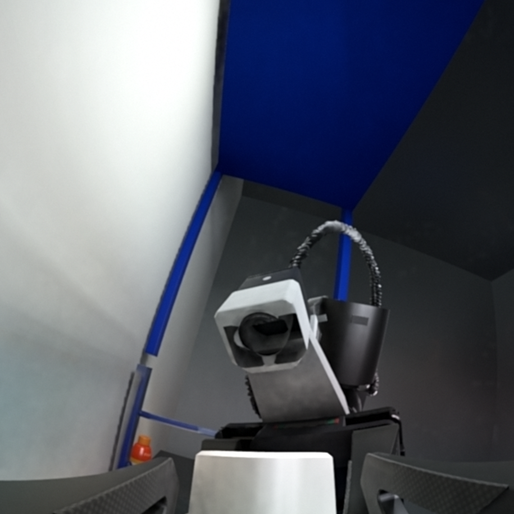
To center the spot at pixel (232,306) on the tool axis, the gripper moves 0.014 m to the left and 0.055 m up.
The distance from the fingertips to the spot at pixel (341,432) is 0.049 m.
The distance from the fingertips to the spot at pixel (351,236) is 0.193 m.
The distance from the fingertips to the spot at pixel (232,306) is 0.066 m.
